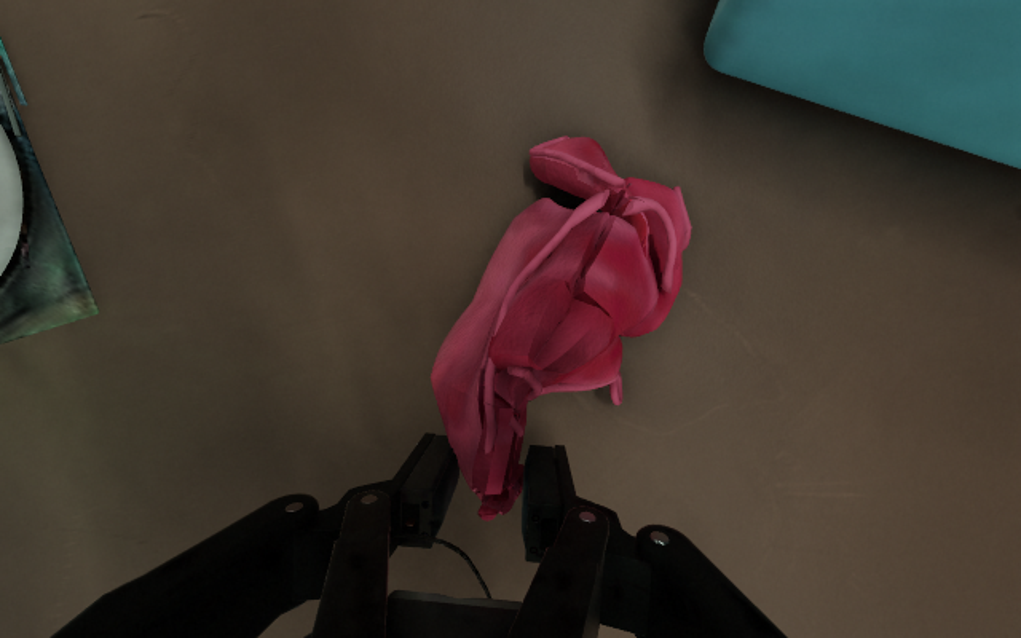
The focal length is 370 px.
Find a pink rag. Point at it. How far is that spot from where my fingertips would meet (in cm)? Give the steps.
Where the fingertips would meet: pixel (493, 461), depth ≈ 16.6 cm
Pink rag: pixel (540, 322), depth ≈ 12.9 cm
Ahead = object depth - fingertip depth = 12.9 - 16.6 = -3.7 cm
Right of the fingertips ≈ 1.8 cm
Down from the fingertips ≈ -6.2 cm
Total distance = sqrt(ahead^2 + right^2 + down^2) = sqrt((-3.7)^2 + 1.8^2 + (-6.2)^2) = 7.4 cm
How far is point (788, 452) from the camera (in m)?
0.21
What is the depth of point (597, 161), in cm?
17.0
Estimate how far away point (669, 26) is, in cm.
19.4
